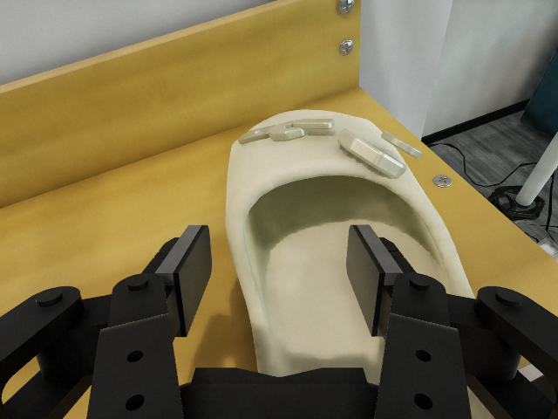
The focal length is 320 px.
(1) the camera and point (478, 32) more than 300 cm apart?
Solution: No
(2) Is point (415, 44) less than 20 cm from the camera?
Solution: No
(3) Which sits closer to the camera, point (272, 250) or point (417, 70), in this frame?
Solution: Point (272, 250) sits closer.
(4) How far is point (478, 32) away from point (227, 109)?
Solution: 124.1 cm or so.
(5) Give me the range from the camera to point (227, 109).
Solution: Depth: 26.1 cm.
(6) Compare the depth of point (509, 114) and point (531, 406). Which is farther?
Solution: point (509, 114)
